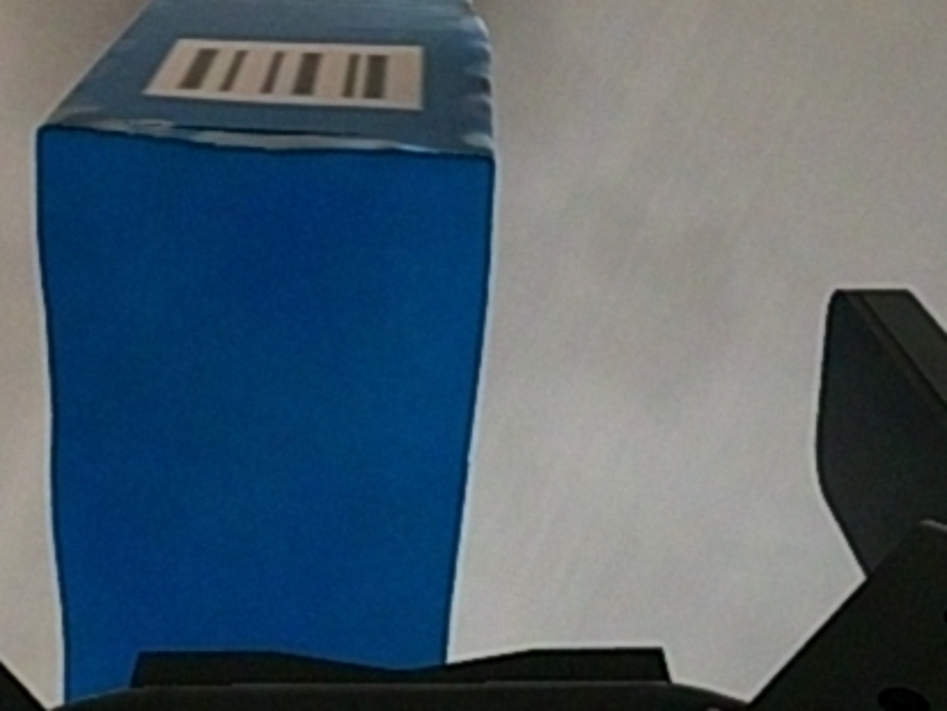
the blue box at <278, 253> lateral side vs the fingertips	left
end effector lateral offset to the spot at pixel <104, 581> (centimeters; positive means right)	-4
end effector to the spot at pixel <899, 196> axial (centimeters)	15
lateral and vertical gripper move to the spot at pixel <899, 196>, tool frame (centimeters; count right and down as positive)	(10, 3)
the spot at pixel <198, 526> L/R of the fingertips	left
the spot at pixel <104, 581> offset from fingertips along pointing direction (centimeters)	1
